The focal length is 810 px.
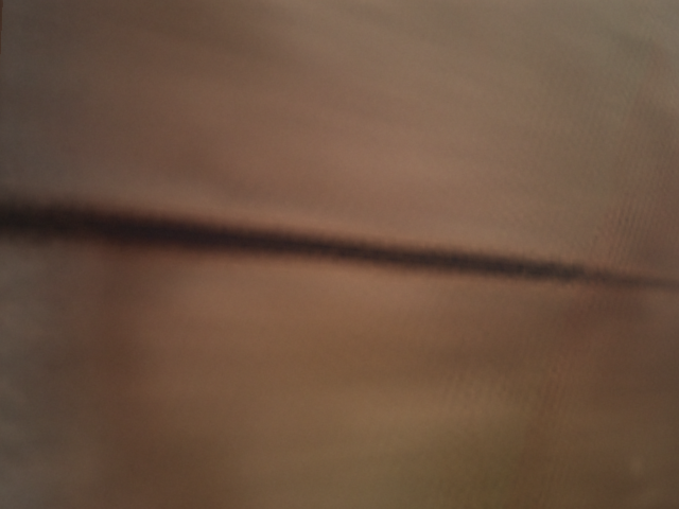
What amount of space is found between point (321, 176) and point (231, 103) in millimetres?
12

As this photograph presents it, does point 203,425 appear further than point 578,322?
No

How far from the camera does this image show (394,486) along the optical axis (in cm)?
8.3

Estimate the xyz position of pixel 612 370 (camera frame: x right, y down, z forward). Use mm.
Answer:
(37, 16, 110)

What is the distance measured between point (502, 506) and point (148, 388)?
4.6cm

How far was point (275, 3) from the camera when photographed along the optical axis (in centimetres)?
8.0

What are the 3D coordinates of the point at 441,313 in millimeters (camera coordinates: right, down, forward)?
(11, 7, 90)

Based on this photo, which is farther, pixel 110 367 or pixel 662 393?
pixel 662 393

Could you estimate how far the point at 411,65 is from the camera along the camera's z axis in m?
0.092

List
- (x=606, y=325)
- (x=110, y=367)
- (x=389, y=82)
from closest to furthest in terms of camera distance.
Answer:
1. (x=110, y=367)
2. (x=389, y=82)
3. (x=606, y=325)

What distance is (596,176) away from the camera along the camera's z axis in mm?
112

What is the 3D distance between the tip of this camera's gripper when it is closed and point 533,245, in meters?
0.036

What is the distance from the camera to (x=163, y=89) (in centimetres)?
7.2

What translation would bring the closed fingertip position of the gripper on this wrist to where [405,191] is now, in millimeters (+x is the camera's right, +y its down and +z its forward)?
(12, -22, 2)

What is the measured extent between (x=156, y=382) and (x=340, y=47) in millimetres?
40

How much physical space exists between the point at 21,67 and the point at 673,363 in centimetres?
9.7

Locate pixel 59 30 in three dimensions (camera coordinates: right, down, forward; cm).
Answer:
(-2.3, -1.8, 6.6)

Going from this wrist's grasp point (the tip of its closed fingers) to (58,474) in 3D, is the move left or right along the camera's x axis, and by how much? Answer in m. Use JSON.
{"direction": "left", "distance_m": 0.017}

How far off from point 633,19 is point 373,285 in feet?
0.225

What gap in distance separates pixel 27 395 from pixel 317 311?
0.094 ft

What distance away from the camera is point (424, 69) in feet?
0.305

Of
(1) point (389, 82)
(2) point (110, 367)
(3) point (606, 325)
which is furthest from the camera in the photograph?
(3) point (606, 325)

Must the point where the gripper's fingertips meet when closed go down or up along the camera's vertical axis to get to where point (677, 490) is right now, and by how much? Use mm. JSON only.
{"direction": "down", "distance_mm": 19}

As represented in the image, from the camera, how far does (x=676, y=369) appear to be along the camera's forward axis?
120 millimetres

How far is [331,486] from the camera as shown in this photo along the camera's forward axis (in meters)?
0.078

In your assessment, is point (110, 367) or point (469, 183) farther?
point (469, 183)

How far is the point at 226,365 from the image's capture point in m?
0.072
